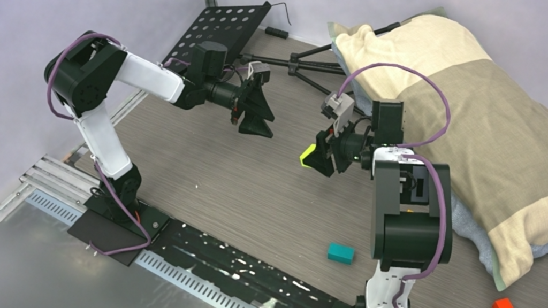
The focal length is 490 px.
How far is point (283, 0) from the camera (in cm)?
148.7
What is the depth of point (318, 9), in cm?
144.3
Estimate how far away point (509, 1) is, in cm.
114.2
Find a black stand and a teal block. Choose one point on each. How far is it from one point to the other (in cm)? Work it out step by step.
Black stand: pixel (234, 37), depth ≈ 142.7 cm
Teal block: pixel (343, 253), depth ≈ 100.3 cm
Difference across the image ≈ 60.5 cm
Depth difference = 142.7 − 100.3 = 42.4 cm
Distance = √(difference across the image² + depth difference²) = √(60.5² + 42.4²) = 73.9 cm
